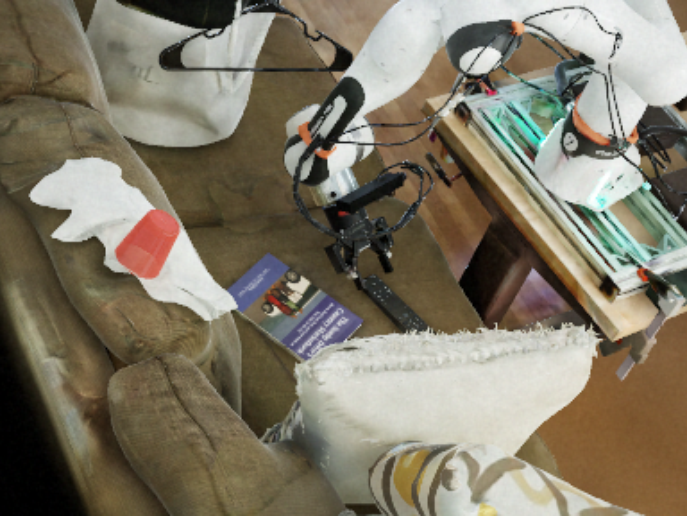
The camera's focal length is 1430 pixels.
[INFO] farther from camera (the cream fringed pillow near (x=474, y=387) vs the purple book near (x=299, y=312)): the purple book
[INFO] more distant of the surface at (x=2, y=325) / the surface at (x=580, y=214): the surface at (x=580, y=214)
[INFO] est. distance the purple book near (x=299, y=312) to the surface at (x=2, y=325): 0.7 metres
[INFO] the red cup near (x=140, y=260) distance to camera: 2.1 metres
